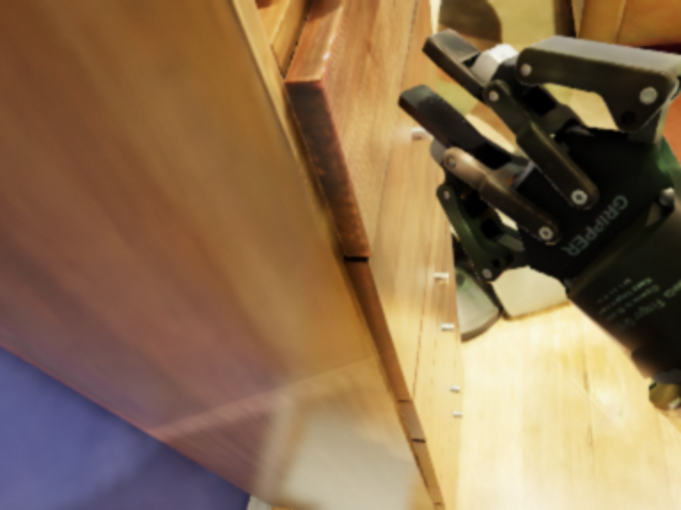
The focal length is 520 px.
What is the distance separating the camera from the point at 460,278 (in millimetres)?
1336

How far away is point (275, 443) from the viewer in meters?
0.67

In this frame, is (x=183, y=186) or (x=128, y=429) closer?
(x=183, y=186)

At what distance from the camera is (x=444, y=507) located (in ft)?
2.83

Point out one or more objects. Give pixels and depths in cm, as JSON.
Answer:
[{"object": "drawer", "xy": [336, 84], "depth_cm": 22.4}]

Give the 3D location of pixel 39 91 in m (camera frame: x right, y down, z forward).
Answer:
(-0.128, -0.070, 0.226)

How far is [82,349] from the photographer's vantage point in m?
0.50

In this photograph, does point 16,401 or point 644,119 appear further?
point 16,401

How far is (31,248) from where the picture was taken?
346mm

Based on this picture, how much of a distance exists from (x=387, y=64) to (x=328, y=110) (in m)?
0.14

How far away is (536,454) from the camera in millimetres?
1108

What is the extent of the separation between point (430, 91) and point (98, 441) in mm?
632

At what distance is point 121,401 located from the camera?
629 millimetres

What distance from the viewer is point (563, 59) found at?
7.75 inches

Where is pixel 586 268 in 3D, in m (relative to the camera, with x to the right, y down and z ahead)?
(0.111, 0.006, 0.233)

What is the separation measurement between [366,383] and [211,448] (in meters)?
0.43

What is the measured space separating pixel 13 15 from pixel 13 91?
43 millimetres

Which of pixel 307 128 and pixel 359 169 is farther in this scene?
pixel 359 169
